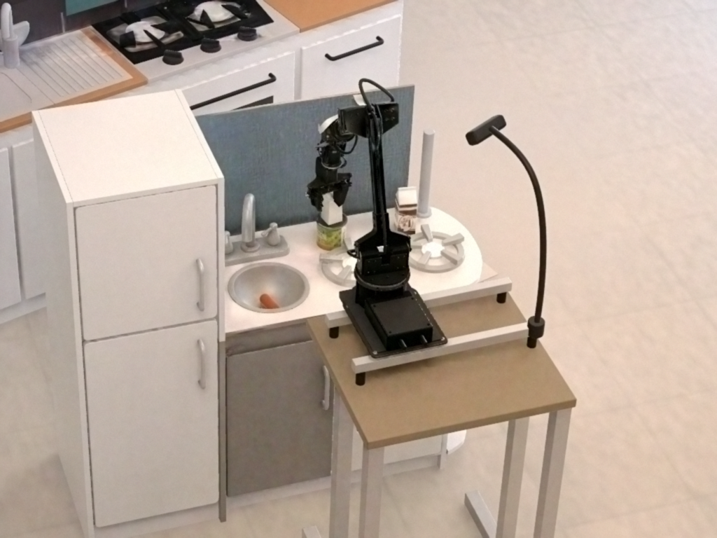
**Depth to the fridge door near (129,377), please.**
I'd say 3.74 meters.

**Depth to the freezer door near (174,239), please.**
I'd say 3.58 meters.

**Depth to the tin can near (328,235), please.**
I'd say 3.96 meters.

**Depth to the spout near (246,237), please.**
I'd say 3.83 meters.

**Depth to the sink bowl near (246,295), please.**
I'd say 3.93 meters.

